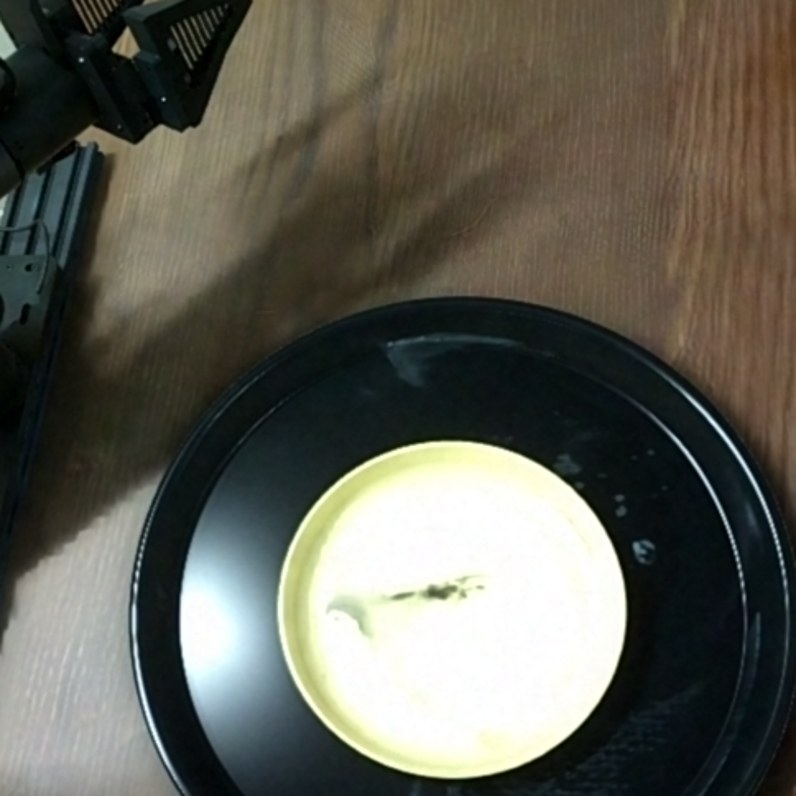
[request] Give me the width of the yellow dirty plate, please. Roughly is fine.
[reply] 0.19 meters
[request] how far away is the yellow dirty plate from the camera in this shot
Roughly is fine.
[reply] 0.68 meters
